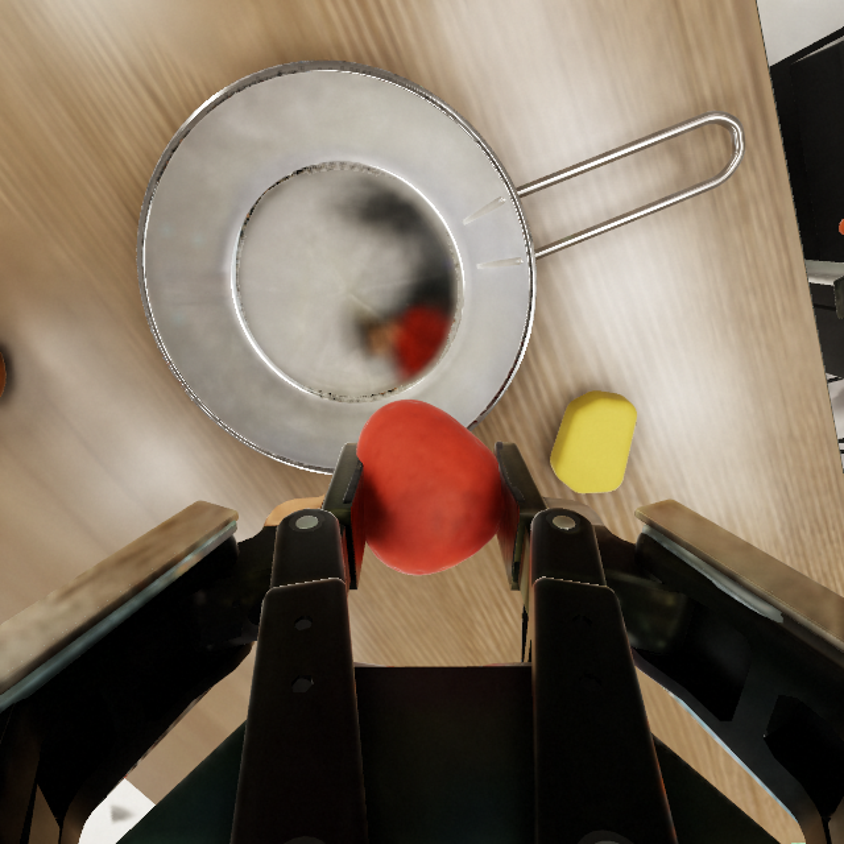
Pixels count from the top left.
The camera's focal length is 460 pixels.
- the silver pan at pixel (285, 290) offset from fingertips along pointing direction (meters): 0.067
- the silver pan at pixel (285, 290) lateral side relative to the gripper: left
